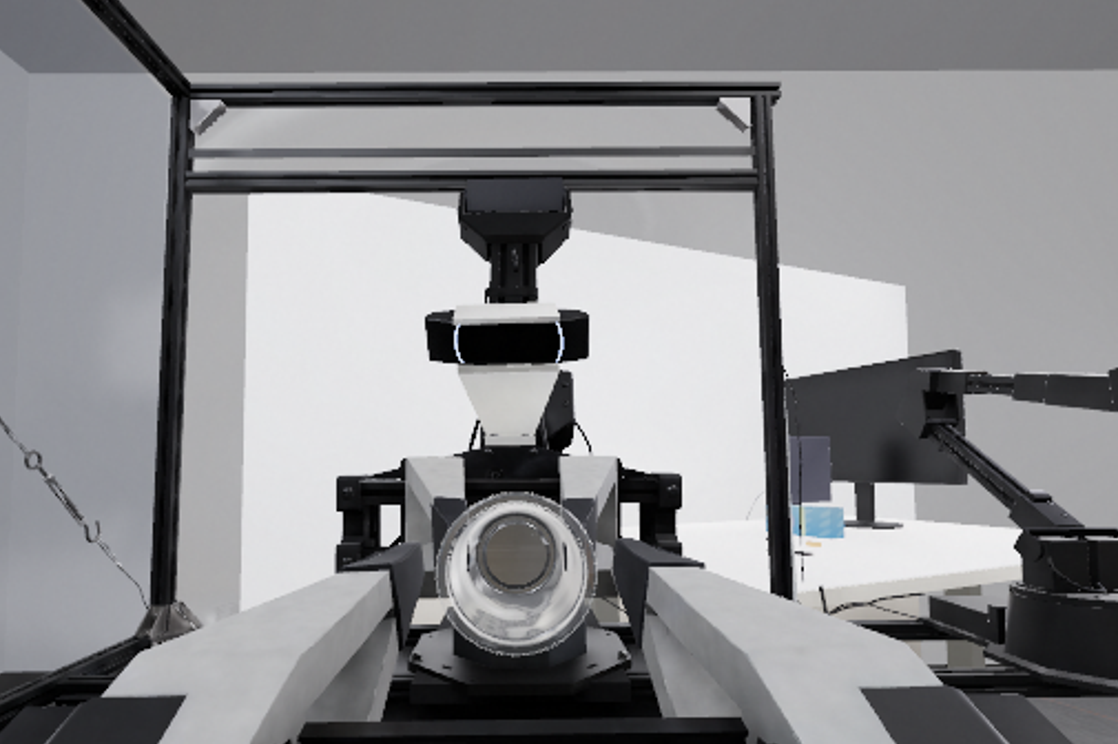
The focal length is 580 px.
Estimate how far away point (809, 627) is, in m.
0.092
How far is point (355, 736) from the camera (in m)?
0.084
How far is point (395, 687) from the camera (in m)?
0.514
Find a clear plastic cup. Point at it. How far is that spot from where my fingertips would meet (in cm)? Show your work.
Where the fingertips would meet: at (518, 575), depth ≈ 16.3 cm
Clear plastic cup: at (488, 605), depth ≈ 17.9 cm
Forward = object depth - fingertip depth = 17.9 - 16.3 = 1.6 cm
Right of the fingertips ≈ -0.9 cm
Down from the fingertips ≈ 1.4 cm
Straight-line distance = sqrt(forward^2 + right^2 + down^2) = sqrt(1.6^2 + (-0.9)^2 + 1.4^2) = 2.3 cm
